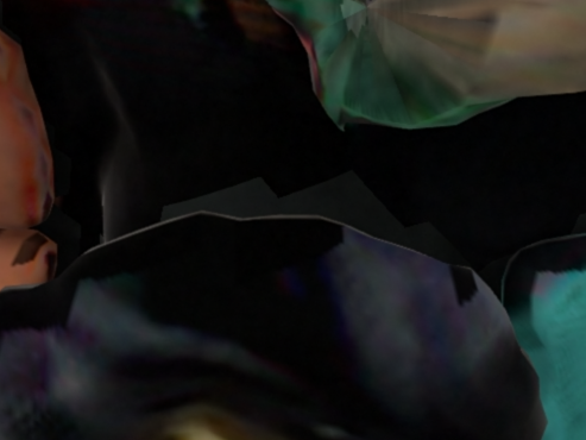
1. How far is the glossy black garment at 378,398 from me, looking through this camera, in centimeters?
8.5
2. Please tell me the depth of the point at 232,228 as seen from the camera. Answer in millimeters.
89
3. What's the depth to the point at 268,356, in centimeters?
8.3
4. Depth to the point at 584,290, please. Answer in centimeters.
14.2
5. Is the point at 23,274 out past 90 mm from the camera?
Yes
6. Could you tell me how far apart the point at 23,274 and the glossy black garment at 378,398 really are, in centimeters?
15.2
